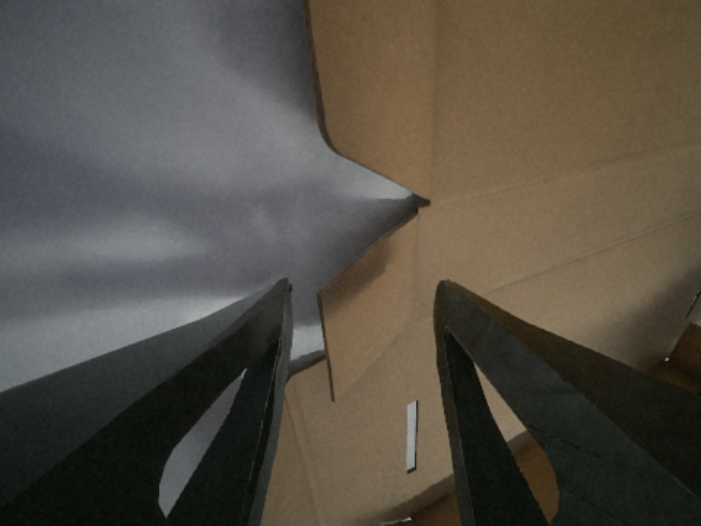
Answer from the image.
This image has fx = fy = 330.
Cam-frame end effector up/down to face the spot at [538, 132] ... Up
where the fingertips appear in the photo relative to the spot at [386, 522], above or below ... Above
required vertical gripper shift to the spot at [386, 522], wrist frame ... 18.0 cm down
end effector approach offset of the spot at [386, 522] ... 2.0 cm
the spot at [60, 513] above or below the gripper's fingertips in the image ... Below
